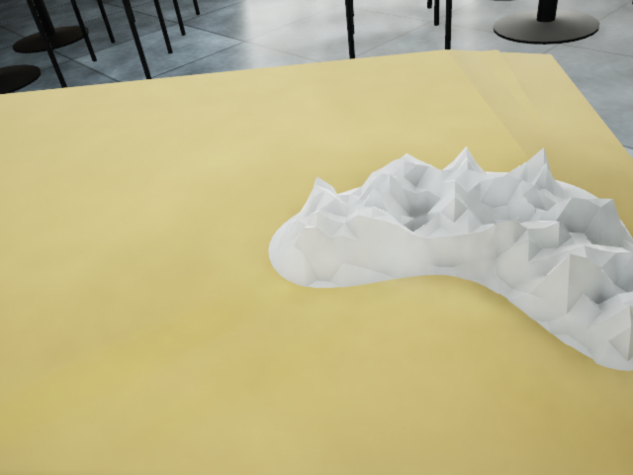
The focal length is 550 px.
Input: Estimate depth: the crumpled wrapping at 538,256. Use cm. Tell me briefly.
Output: 27.0 cm or so.
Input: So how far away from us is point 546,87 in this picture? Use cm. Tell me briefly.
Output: Looks like 46.9 cm.
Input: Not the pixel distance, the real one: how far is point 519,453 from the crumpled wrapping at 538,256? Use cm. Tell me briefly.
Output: I get 10.0 cm.
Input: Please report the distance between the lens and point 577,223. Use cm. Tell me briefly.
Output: Roughly 27.8 cm from the viewpoint.
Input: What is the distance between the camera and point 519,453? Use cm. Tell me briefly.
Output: Estimated at 20.7 cm.
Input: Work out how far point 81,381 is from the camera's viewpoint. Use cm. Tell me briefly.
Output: Its depth is about 25.9 cm.
